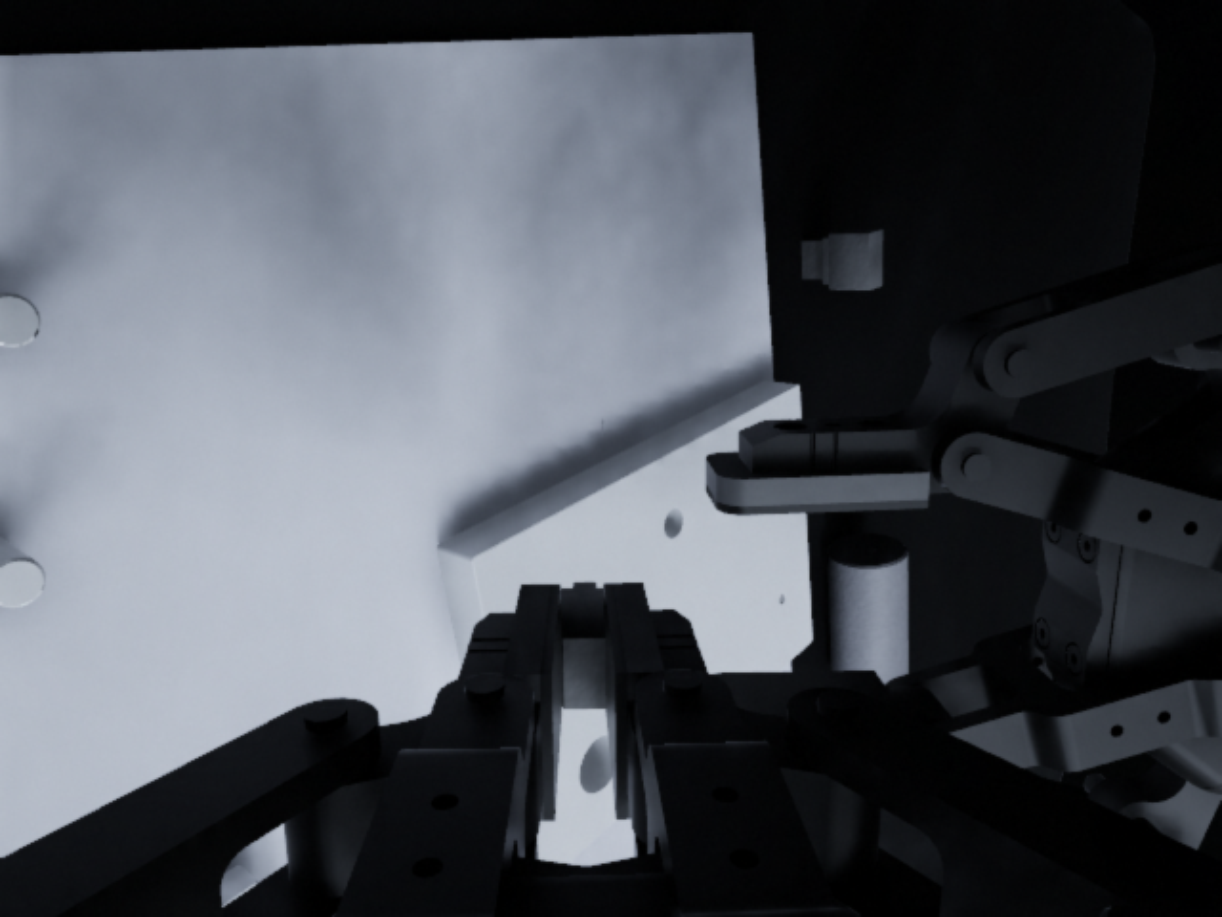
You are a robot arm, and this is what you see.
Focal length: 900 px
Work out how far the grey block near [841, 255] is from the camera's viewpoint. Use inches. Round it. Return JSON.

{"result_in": 13}

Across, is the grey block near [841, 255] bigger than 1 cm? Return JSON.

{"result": true}

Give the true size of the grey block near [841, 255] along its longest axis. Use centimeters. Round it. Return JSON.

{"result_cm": 3}

